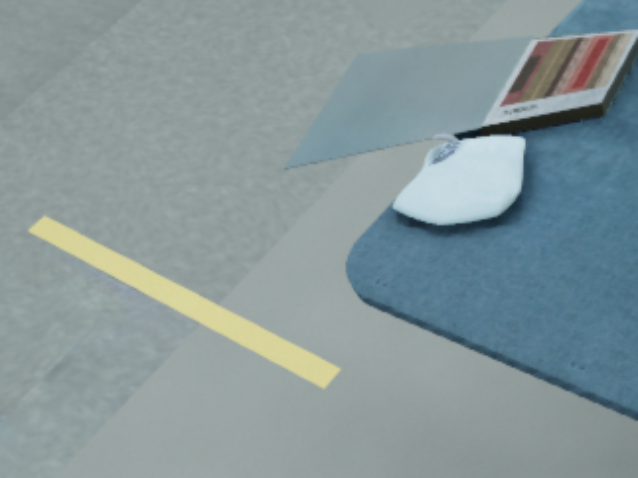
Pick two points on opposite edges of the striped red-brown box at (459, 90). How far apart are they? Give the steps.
Real size ≈ 39.5 cm
Opposite edges: (320, 111), (633, 64)
Size in pixels = sqrt((633 - 320)^2 + (111 - 64)^2) = 317 px
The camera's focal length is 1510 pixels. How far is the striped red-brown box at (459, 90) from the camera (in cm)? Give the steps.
Distance from the camera = focal length * real size / size in pixels = 1510 * 39.5 / 317 = 188.2 cm
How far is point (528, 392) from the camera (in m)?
2.45
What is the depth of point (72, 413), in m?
2.68
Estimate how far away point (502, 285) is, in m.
1.62
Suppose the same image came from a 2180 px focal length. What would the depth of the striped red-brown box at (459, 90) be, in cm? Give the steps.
Distance from the camera = focal length * real size / size in pixels = 2180 * 39.5 / 317 = 271.6 cm
